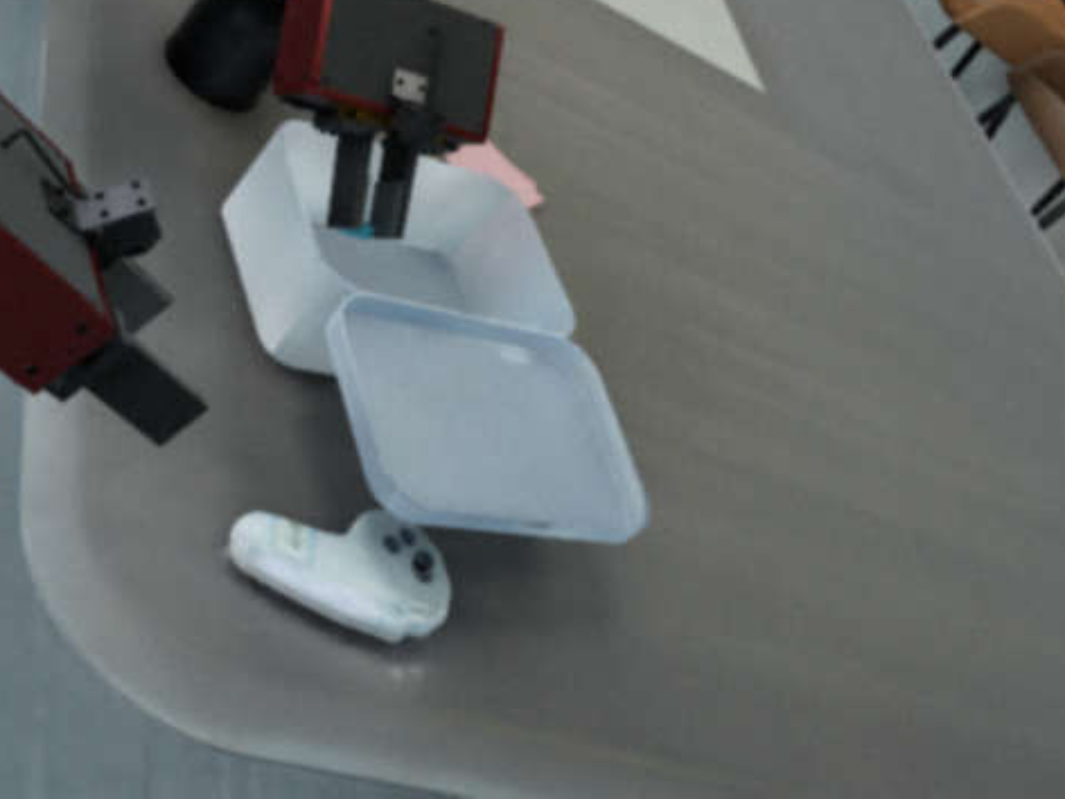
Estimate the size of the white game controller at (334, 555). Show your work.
Physical size: about 13.2 cm
Edge pixels: (239, 520), (448, 598)
Size in the image = sqrt((448 - 239)^2 + (598 - 520)^2) = 223 px
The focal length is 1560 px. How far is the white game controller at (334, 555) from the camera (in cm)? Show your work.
Depth = focal length * physical size / size in the image = 1560 * 13.2 / 223 = 92.3 cm
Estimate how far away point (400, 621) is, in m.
0.88
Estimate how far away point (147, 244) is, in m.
0.68
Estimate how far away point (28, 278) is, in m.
0.60
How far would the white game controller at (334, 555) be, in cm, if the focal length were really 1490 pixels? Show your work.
Depth = focal length * physical size / size in the image = 1490 * 13.2 / 223 = 88.2 cm
